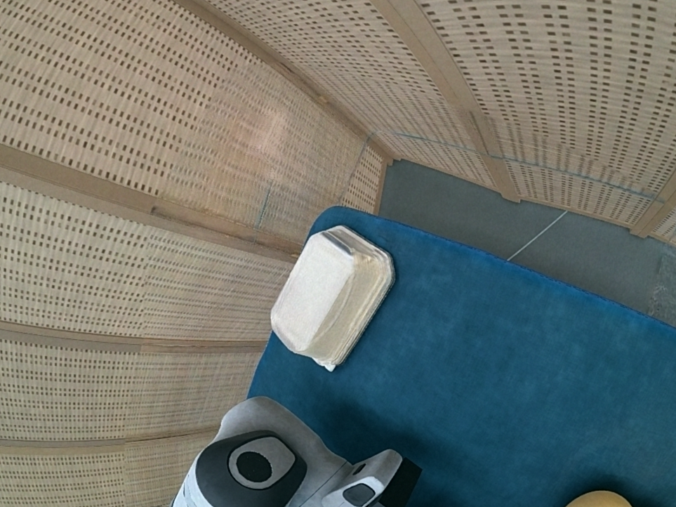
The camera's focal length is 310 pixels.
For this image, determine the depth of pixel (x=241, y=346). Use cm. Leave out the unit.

116.4

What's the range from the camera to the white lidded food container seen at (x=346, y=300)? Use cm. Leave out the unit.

37.7

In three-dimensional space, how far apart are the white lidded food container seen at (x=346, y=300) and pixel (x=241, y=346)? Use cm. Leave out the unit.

93.2

